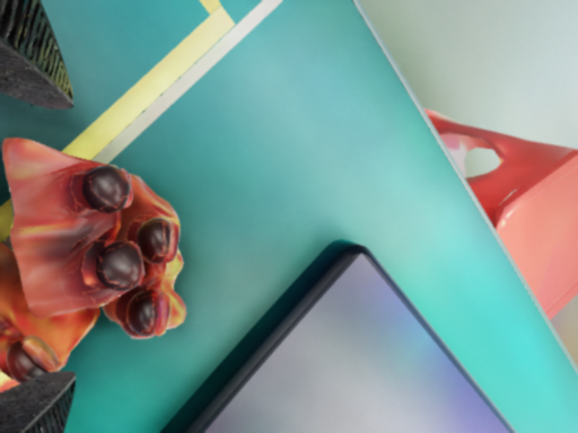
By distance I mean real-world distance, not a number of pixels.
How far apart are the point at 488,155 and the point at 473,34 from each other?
0.351 metres

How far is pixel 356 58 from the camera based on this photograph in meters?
0.291

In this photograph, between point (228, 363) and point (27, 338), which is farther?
point (228, 363)

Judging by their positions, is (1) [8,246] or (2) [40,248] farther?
(1) [8,246]

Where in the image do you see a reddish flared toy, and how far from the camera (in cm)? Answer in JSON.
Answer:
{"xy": [78, 263], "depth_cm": 19.2}

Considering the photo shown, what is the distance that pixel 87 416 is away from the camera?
0.247 meters

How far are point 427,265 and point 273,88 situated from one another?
0.169 metres

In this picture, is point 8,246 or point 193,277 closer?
point 8,246

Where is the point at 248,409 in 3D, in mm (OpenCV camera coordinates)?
(-22, 105, 267)

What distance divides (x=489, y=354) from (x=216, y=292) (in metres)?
0.250

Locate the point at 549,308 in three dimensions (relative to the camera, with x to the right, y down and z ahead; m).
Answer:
(0.463, 0.164, 0.874)

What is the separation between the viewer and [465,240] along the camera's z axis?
363mm

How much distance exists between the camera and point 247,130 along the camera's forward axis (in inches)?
10.43

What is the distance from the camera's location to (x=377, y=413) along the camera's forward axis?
0.316 meters

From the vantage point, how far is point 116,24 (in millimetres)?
225

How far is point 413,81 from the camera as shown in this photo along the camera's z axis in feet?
4.238

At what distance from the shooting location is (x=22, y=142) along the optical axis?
0.192m

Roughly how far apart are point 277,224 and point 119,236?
0.090 m
